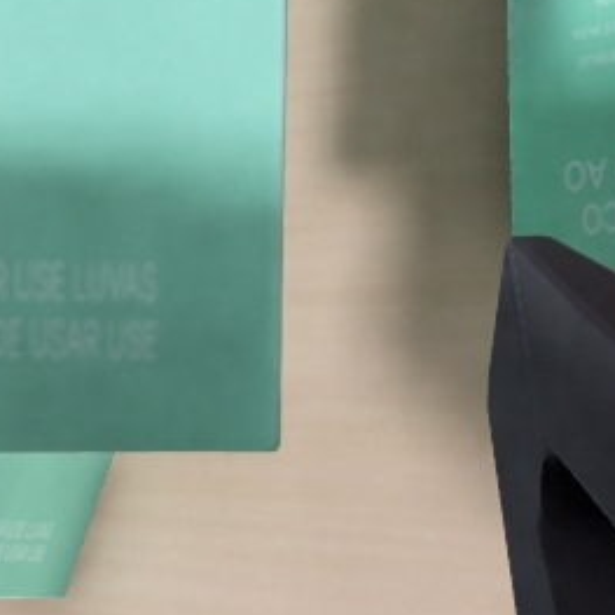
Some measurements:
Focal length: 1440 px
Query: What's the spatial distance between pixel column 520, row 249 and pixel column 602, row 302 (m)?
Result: 0.013
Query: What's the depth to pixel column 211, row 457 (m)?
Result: 0.307
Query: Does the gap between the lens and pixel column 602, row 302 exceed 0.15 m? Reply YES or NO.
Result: NO.
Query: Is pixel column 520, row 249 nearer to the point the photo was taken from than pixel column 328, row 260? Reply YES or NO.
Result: YES.
